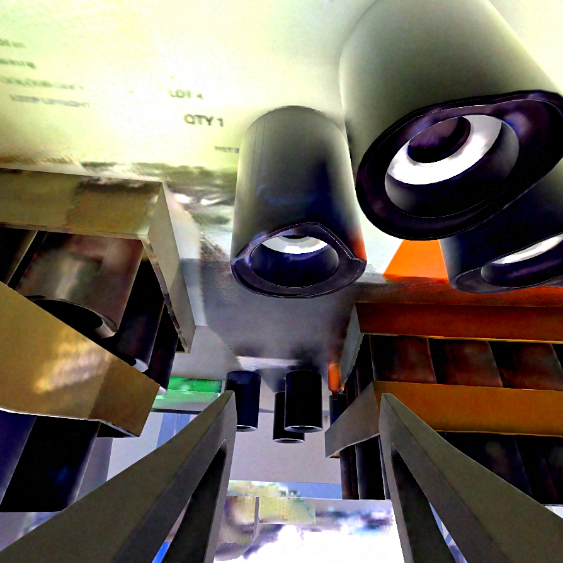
1. How much more distant from the viewpoint is the cardboard tray located at (138, 209) than the dark hollow cylinder located at (307, 186)? Roughly is fine. Spell it out.
nine centimetres
2. How much more distant from the viewpoint is point (549, 358) than point (130, 172)? Roughly is fine. Spell it out.
sixteen centimetres
3. How much more distant from the viewpoint is point (160, 283) than the brown box located at (9, 372)? Roughly is fine. Spell it out.
fourteen centimetres
4. How much more distant from the viewpoint is point (101, 340) than point (314, 168)? Roughly is fine. Spell it out.
fifteen centimetres
5. How far apart are the cardboard tray located at (138, 209) and the brown box located at (9, 372) in real space, point to point? Roughly is fine. Spell it out.
fifteen centimetres
6. I need to know which of point (205, 216) and point (562, 519) is farther from the camera.
point (205, 216)
7. how far away is the dark hollow cylinder located at (307, 186) from point (205, 216)
Roughly is fine. Spell it out.
eighteen centimetres
8. Between point (549, 358) and point (101, 340), how far is it? Roughly is fine. Spell it out.
fifty-seven centimetres
